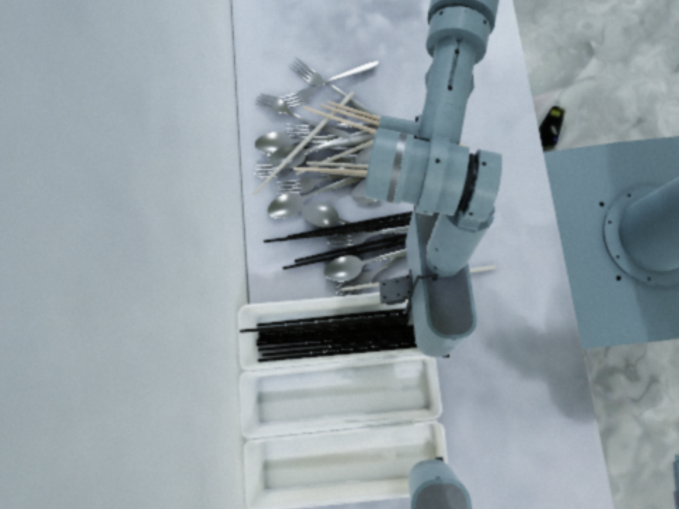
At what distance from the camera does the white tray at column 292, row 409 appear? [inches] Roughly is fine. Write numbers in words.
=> Twenty-seven inches
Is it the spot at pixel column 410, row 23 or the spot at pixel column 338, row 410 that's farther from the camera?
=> The spot at pixel column 410, row 23
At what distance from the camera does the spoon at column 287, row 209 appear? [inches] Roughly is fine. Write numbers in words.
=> Thirty inches
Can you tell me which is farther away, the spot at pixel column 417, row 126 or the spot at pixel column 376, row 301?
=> The spot at pixel column 376, row 301
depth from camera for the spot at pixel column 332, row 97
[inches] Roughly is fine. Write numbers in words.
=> Thirty-two inches
